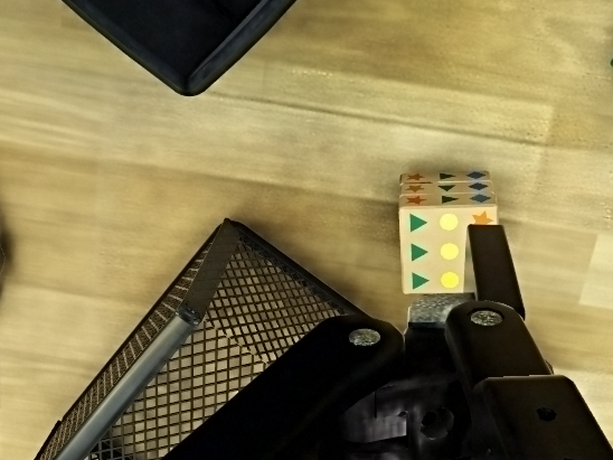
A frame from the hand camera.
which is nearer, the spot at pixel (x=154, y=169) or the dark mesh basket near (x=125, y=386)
the dark mesh basket near (x=125, y=386)

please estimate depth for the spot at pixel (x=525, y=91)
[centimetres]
~25.1 centimeters

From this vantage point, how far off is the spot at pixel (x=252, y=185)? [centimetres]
~27.6 centimeters

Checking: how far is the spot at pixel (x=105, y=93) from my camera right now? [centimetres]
~26.8 centimeters

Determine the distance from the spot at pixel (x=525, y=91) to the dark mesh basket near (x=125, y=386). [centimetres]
~14.8 centimeters

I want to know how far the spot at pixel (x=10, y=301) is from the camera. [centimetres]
~30.6 centimeters

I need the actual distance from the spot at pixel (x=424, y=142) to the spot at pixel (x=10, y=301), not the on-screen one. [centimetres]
~15.9 centimeters

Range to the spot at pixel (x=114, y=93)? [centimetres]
~26.8 centimeters

